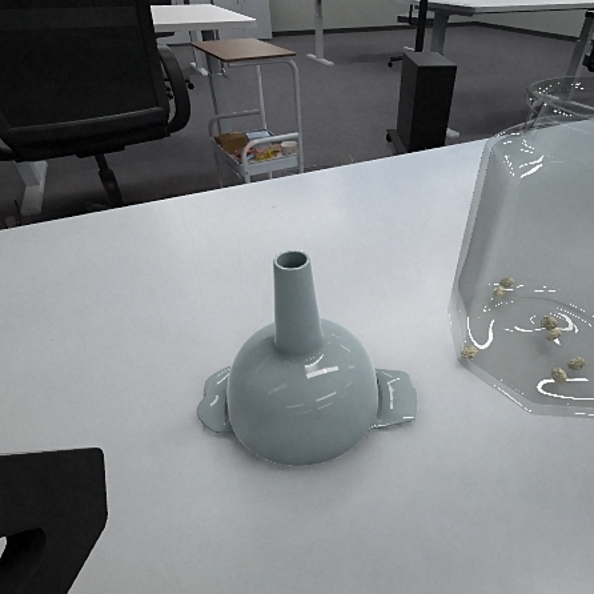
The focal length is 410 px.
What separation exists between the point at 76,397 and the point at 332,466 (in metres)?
0.143

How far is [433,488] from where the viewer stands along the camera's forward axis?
0.171 metres

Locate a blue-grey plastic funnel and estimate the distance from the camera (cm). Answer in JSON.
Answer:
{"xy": [297, 384], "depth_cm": 17.6}

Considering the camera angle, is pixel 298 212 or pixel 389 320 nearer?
pixel 389 320

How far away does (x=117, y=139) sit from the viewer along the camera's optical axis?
137.2 centimetres

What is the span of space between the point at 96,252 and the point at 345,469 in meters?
0.270

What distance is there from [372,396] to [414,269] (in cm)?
14.1

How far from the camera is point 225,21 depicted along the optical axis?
1.672m

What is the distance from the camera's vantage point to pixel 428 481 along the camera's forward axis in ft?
0.571

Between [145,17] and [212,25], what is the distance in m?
0.503

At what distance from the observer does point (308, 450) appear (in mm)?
179

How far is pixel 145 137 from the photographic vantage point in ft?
4.632

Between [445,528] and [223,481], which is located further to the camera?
[223,481]

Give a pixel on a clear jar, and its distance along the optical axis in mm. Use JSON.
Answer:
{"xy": [569, 252], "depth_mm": 146}

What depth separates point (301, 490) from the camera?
6.98 inches

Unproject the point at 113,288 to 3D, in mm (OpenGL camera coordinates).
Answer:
(-127, 5, -308)

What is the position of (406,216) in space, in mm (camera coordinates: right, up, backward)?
(104, 73, -369)

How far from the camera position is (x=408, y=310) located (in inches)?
10.46

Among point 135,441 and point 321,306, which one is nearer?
point 135,441
